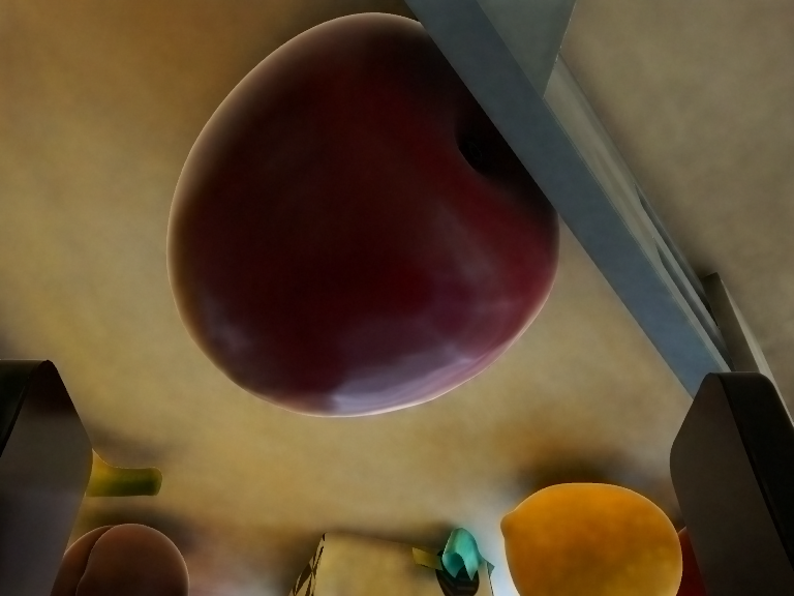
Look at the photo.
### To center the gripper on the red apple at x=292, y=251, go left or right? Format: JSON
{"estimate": "left"}

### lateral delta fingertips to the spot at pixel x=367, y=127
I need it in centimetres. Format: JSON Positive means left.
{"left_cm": 0.4}

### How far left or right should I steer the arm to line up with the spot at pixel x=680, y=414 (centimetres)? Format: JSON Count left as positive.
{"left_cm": -9.8}

